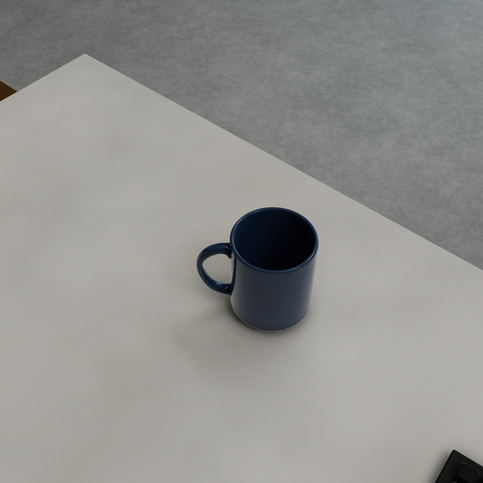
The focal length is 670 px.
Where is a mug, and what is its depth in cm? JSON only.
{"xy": [265, 275], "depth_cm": 57.8}
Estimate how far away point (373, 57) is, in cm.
222.3
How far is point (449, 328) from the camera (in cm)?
65.0
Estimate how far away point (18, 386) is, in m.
0.608
